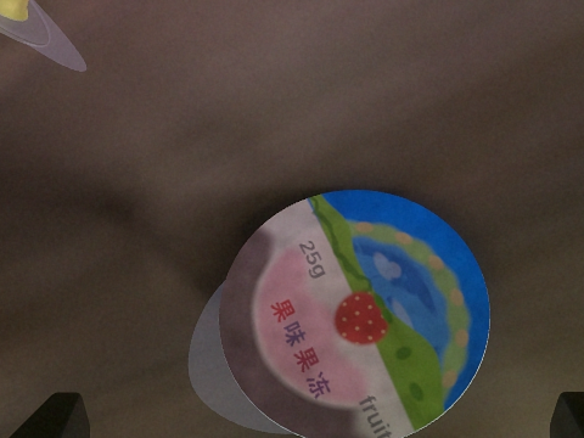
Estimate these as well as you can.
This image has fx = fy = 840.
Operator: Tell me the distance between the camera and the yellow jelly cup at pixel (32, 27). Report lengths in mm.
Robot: roughly 119 mm
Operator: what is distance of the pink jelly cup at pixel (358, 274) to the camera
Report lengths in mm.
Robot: roughly 157 mm
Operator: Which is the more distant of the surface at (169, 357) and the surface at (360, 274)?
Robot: the surface at (169, 357)
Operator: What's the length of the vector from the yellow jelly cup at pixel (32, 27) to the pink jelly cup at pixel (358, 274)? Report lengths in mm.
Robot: roughly 72 mm
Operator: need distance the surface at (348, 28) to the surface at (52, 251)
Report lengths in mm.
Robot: roughly 83 mm
